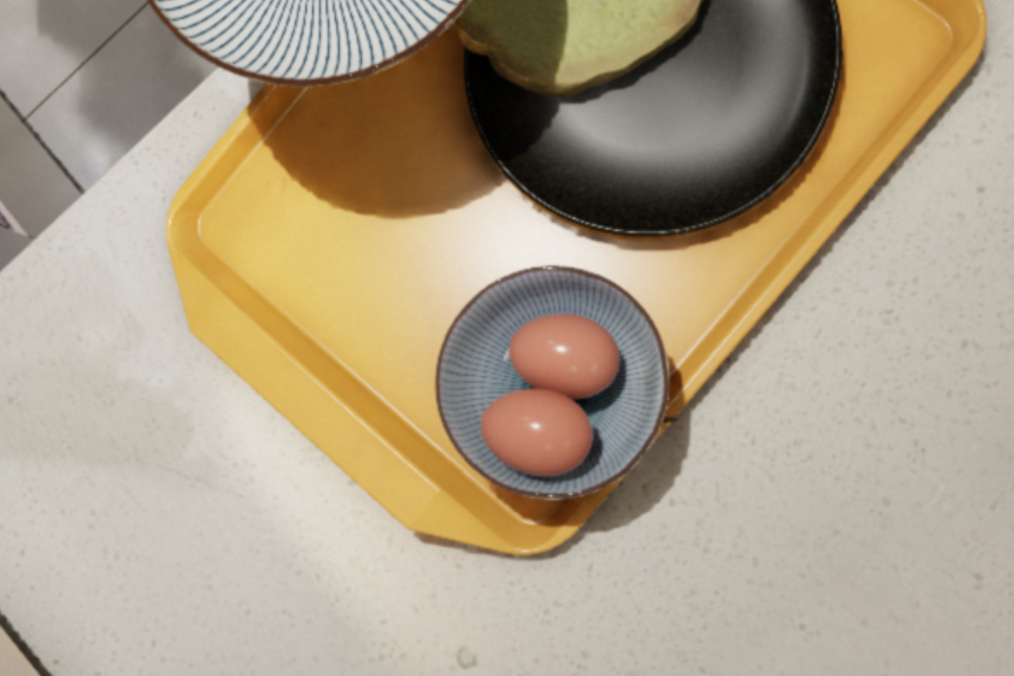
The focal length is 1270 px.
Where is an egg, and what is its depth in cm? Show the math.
Location: (594, 356)
Opposite edges: (509, 356), (619, 356)
Apparent span = 619 - 509 = 110 px
Real span: about 5.6 cm
Distance from the camera = focal length * real span / apparent span = 1270 * 5.6 / 110 = 64.7 cm
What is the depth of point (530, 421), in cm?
62.3
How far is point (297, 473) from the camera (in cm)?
71.7
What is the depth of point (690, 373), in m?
0.67
